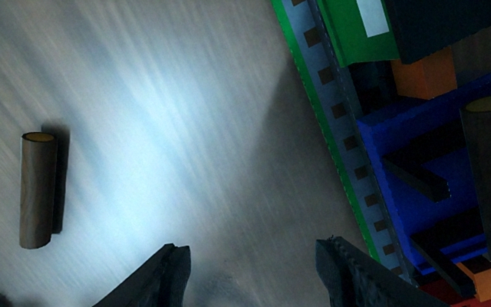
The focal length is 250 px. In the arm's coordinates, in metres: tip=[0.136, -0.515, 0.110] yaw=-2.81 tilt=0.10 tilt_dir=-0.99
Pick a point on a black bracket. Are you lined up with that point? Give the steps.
Black bracket: at (453, 140)
Going straight down, the gripper lands at: (249, 169)
Offset right in the image ≈ 0.092 m
Offset up in the image ≈ 0.036 m
Image right, in the arm's axes = (cos(yaw), sin(yaw)) = (cos(-2.81), sin(-2.81)) = (-0.946, -0.326)
Image up, in the arm's axes = (-sin(yaw), cos(yaw)) = (0.326, -0.946)
Move = offset right · image right + offset up · image up = 0.092 · (-0.946, -0.326) + 0.036 · (0.326, -0.946) = (-0.075, -0.064) m
New position = tip + move = (0.136, -0.515) + (-0.075, -0.064) = (0.061, -0.579) m
Length of the move = √((-0.075)² + (-0.064)²) = 0.099 m
Lined up (within 0.02 m)? 0.099 ≥ 0.02, so no
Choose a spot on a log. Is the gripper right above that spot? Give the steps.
Log: at (40, 189)
Going straight down, the gripper lands at: (249, 169)
Offset right in the image ≈ -0.140 m
Offset up in the image ≈ -0.006 m
Image right, in the arm's axes = (cos(yaw), sin(yaw)) = (cos(-2.81), sin(-2.81)) = (-0.946, -0.326)
Image up, in the arm's axes = (-sin(yaw), cos(yaw)) = (0.326, -0.946)
Move = offset right · image right + offset up · image up = -0.140 · (-0.946, -0.326) + (-0.006) · (0.326, -0.946) = (0.130, 0.051) m
New position = tip + move = (0.136, -0.515) + (0.130, 0.051) = (0.266, -0.464) m
Length of the move = √(0.130² + 0.051²) = 0.140 m
Lined up (within 0.02 m)? 0.140 ≥ 0.02, so no
